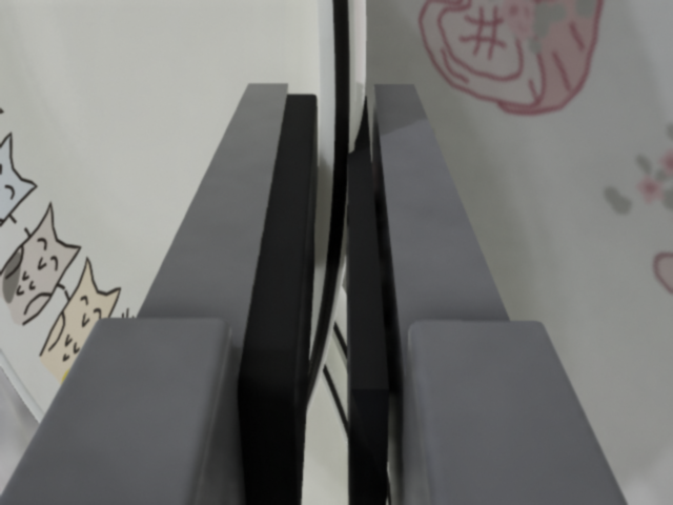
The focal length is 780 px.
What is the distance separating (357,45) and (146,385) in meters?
0.040

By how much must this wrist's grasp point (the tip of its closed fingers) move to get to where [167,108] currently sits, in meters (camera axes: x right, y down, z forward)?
(-0.031, -0.015, 0.062)

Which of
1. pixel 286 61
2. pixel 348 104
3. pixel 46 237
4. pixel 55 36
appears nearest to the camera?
pixel 348 104

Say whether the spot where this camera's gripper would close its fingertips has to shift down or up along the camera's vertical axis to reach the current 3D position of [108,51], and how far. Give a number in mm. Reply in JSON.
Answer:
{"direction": "up", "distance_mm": 29}

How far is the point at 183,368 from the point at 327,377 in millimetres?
148

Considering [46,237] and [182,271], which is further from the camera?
[46,237]

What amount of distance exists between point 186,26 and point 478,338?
0.350 ft

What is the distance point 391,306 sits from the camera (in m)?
0.051

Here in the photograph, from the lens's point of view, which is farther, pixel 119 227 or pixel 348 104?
pixel 119 227

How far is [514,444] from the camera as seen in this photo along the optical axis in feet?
0.102

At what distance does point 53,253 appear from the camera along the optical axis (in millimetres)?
195

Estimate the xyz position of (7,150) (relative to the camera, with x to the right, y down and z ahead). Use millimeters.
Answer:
(-86, -26, 203)

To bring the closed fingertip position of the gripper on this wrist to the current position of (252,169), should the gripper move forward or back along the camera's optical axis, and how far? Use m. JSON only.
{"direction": "back", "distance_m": 0.020}

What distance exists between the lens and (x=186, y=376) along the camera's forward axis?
0.113ft

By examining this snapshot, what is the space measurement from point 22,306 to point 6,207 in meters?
0.027

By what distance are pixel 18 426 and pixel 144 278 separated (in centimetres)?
50.4

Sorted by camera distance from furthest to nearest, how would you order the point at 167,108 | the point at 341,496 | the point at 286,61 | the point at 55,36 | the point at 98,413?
the point at 341,496
the point at 55,36
the point at 167,108
the point at 286,61
the point at 98,413

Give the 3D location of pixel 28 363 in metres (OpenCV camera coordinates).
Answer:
(-0.075, 0.027, 0.191)

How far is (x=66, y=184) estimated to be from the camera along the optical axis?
7.52 inches

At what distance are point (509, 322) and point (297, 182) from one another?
0.090ft

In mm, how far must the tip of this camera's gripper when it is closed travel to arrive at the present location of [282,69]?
32

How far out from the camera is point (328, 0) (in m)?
0.061

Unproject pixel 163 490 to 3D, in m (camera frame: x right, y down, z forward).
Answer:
(-0.006, 0.009, 0.029)

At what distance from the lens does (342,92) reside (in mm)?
64

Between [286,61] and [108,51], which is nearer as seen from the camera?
[286,61]

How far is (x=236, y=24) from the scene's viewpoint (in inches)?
4.67

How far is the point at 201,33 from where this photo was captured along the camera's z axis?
12.7 centimetres
